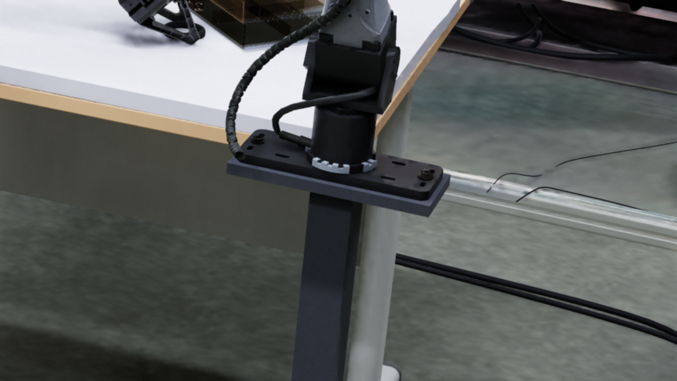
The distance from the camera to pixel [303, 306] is 2.18m.
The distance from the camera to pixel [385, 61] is 2.08m.
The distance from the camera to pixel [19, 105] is 2.85m.
